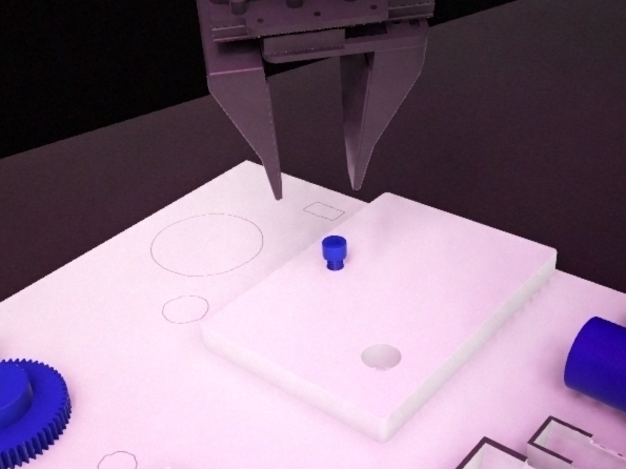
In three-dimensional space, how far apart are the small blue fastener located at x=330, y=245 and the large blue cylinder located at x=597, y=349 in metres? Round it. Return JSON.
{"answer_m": 0.14}
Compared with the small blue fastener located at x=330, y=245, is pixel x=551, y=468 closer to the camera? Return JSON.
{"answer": true}
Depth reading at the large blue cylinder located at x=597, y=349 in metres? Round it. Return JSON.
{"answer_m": 0.37}
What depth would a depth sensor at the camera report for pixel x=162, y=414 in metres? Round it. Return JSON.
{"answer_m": 0.39}
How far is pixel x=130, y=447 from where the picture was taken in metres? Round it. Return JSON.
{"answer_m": 0.37}
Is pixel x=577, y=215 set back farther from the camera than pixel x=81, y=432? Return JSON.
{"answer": true}
